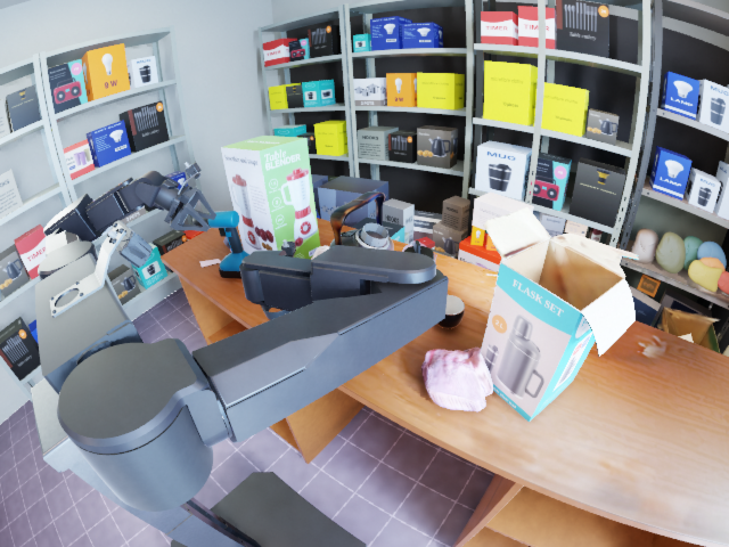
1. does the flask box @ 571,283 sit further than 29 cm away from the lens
Yes.
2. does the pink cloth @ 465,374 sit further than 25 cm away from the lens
Yes.
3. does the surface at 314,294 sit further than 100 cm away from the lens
No.
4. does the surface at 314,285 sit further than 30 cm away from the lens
Yes.
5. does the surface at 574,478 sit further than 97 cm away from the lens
No.
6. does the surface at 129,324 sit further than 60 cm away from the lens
No.
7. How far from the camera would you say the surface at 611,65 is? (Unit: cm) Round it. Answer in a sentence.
It's roughly 103 cm from the lens.
